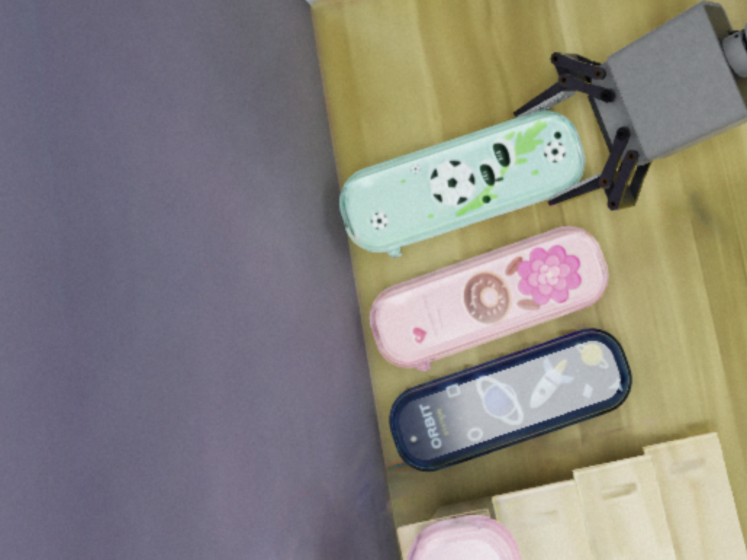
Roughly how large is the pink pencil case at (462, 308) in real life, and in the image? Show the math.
Real span: about 21.9 cm
Endpoints: (375, 340), (604, 258)
Span in pixels = sqrt((604 - 375)^2 + (340 - 258)^2) = 243 px
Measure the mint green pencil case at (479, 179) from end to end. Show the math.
Real span: about 21.7 cm
Endpoints: (345, 224), (581, 146)
Span in pixels = sqrt((581 - 345)^2 + (224 - 146)^2) = 249 px
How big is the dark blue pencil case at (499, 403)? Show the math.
Real span: about 22.0 cm
Endpoints: (393, 439), (628, 360)
Span in pixels = sqrt((628 - 393)^2 + (439 - 360)^2) = 248 px
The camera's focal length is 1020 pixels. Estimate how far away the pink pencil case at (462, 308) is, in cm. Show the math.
Distance from the camera = focal length * real span / span in pixels = 1020 * 21.9 / 243 = 91.9 cm
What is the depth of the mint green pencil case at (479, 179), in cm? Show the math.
Distance from the camera = focal length * real span / span in pixels = 1020 * 21.7 / 249 = 88.9 cm
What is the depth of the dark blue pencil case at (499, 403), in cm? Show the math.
Distance from the camera = focal length * real span / span in pixels = 1020 * 22.0 / 248 = 90.5 cm
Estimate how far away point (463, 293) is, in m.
0.913
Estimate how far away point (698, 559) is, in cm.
85.8
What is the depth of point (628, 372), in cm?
90.8
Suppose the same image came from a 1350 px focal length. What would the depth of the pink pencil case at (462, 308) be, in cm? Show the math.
Distance from the camera = focal length * real span / span in pixels = 1350 * 21.9 / 243 = 121.7 cm
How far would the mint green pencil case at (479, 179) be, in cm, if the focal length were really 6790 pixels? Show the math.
Distance from the camera = focal length * real span / span in pixels = 6790 * 21.7 / 249 = 591.7 cm
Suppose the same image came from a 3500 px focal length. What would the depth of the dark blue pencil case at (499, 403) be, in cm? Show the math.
Distance from the camera = focal length * real span / span in pixels = 3500 * 22.0 / 248 = 310.5 cm
